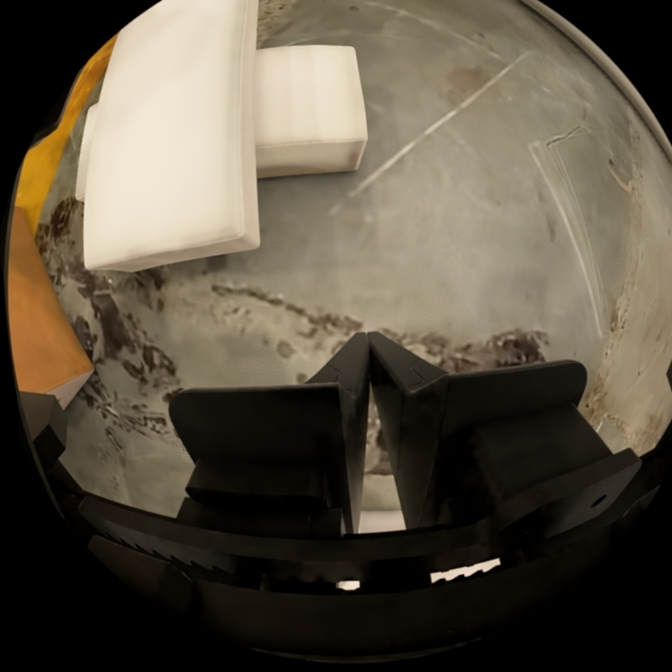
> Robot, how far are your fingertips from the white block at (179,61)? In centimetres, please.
17.6 centimetres.
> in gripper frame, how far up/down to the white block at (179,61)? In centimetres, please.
Shift 14.3 centimetres up.
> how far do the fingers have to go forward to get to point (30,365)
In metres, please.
Looks like 0.008 metres.
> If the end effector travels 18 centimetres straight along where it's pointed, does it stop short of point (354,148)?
no
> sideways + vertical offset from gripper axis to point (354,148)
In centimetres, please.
You'd move 0.2 centimetres left and 9.1 centimetres up.
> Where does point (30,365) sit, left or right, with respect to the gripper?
Going by the photo, left.
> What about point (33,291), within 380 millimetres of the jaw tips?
yes
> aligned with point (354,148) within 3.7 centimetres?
no
